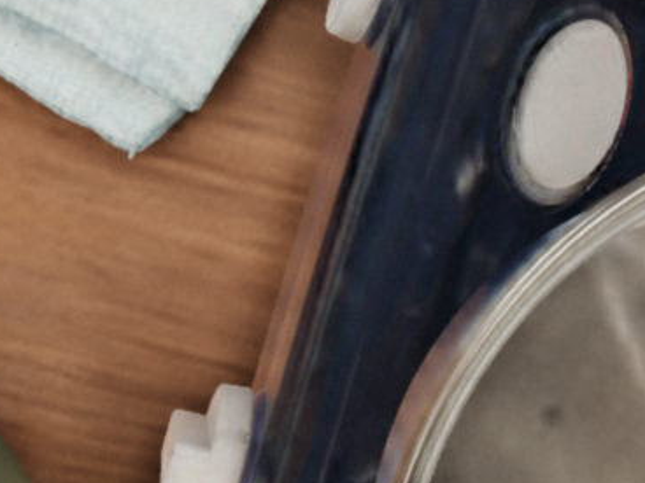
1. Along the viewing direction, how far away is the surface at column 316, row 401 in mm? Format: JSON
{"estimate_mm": 150}
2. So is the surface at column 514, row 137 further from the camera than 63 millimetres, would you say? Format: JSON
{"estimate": true}
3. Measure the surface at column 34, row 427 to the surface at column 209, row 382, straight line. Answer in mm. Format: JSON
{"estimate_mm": 35}
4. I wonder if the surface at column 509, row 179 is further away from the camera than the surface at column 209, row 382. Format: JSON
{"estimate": false}
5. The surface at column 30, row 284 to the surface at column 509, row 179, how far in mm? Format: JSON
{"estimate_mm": 93}
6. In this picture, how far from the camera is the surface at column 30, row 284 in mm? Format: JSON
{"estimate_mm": 183}
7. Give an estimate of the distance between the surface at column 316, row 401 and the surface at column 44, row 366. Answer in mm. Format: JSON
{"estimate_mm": 63}
